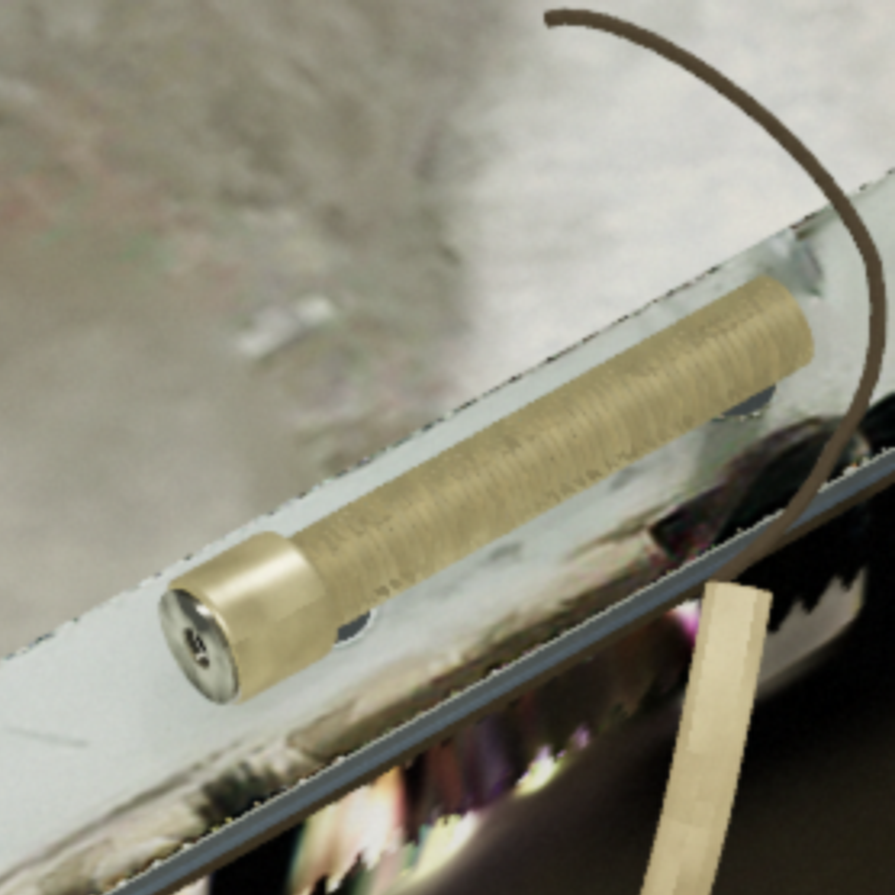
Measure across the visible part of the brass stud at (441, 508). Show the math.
Real size ≈ 12.1 cm
Edge pixels: (174, 659), (801, 307)
Size in pixels = √((801 − 174)² + (659 − 307)²) = 719 px
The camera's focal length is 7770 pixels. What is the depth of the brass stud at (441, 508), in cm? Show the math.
Distance from the camera = focal length × real size ÷ size in pixels = 7770 × 12.1 ÷ 719 = 130.8 cm
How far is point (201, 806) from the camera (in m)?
1.225
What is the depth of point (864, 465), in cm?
126.2
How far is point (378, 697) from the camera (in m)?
1.236
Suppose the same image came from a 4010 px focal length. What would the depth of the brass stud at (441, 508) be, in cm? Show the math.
Distance from the camera = focal length × real size ÷ size in pixels = 4010 × 12.1 ÷ 719 = 67.5 cm
